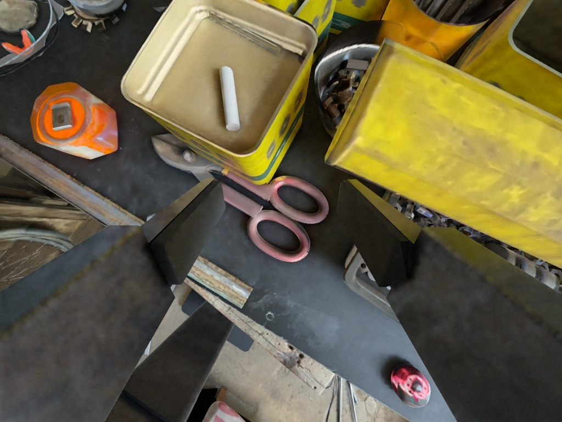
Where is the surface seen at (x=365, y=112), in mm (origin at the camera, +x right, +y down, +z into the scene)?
(54, -62, 108)

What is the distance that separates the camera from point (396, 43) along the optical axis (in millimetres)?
117

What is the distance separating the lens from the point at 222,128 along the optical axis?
0.16 metres

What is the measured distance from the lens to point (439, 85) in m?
0.11

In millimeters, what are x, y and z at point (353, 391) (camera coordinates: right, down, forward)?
(432, 1070, 1004)

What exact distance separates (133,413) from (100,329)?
536mm

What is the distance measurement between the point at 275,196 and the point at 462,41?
0.972 feet

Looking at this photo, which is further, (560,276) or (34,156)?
(34,156)

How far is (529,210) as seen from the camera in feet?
0.37

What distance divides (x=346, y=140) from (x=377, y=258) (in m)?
0.10

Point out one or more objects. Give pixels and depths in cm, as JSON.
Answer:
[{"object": "long yellow case", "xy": [444, 116], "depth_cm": 10.8}, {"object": "red handled tin snips", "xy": [162, 144], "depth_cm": 24.0}, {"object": "yellow square tin", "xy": [273, 160], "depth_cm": 20.0}, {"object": "long narrow strip", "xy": [7, 150], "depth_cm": 25.4}, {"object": "orange tape measure", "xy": [70, 123], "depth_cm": 21.5}]

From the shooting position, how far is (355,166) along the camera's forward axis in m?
0.13

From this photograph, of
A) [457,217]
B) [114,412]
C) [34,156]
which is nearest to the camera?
[457,217]

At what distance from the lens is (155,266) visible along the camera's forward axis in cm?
3.9

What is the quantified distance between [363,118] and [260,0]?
0.14 meters

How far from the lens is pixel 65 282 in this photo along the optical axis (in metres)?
0.02

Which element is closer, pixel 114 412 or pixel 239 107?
pixel 239 107

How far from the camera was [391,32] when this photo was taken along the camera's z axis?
213mm
